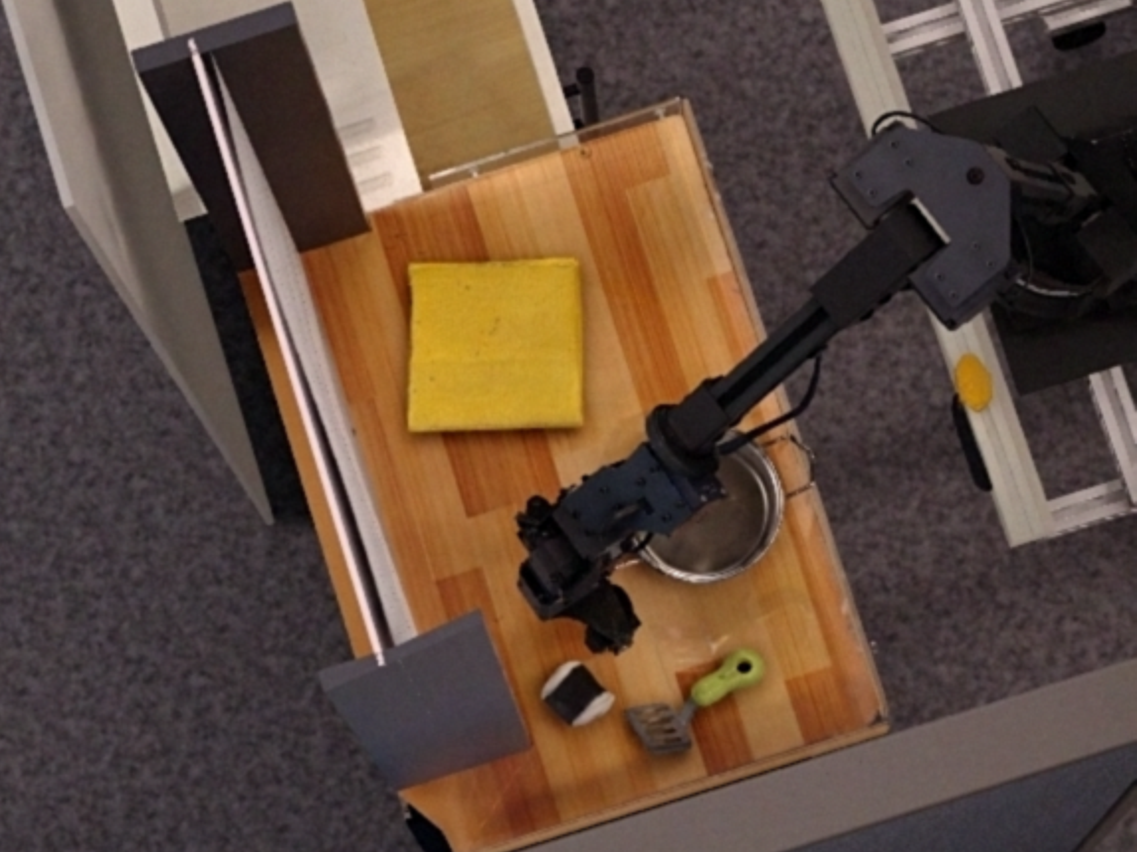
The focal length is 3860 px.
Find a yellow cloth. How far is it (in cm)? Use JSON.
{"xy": [529, 375], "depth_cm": 232.6}
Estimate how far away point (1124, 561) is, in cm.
289.9
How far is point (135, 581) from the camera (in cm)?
294.1
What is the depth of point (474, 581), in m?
2.32
